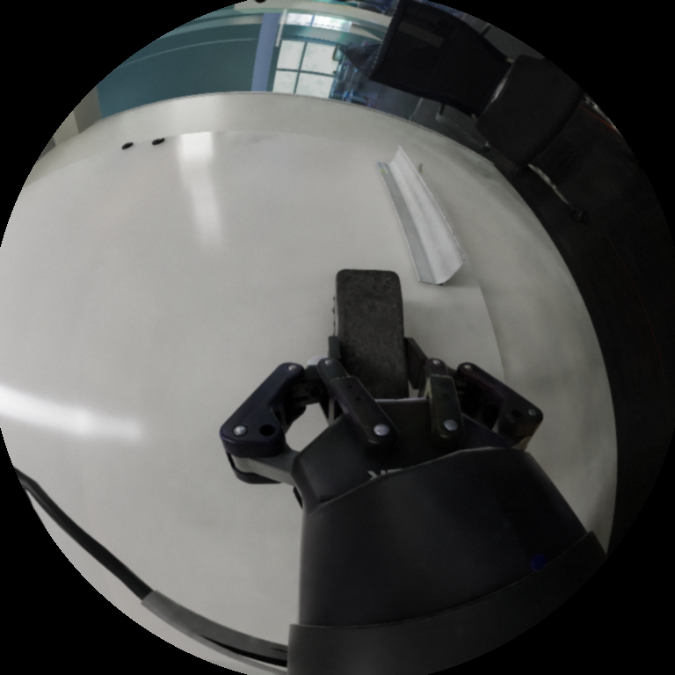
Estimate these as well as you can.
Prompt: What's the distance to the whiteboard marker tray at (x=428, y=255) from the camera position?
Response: 11.2 in.

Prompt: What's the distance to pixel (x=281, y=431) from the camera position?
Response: 3.0 in.

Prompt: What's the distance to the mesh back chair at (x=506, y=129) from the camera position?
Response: 19.2 in.

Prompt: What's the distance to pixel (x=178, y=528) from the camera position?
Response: 4.5 in.

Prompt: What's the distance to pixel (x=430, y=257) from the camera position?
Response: 11.1 in.

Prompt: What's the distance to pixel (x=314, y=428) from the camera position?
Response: 6.9 in.

